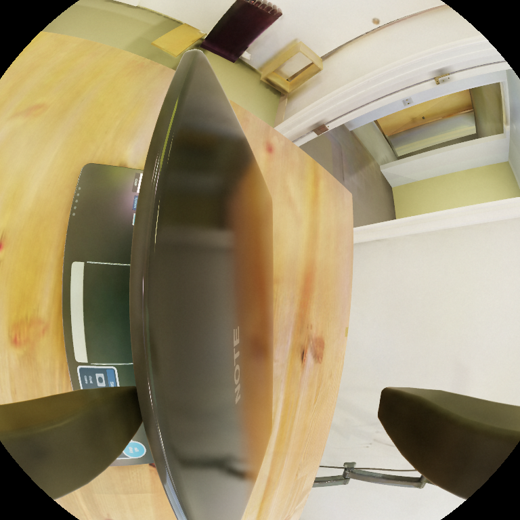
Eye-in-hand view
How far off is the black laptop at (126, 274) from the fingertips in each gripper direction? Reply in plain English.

11 centimeters to the left, 5 centimeters up and 9 centimeters forward to reach the black laptop.

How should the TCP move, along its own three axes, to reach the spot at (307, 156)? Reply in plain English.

Roughly 9 centimeters to the right, 28 centimeters up and 28 centimeters forward.

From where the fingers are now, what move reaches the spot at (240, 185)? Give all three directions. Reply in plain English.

Go 1 centimeter to the left, 10 centimeters up and 5 centimeters forward.

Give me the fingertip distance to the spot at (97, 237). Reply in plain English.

I estimate 17 centimeters.

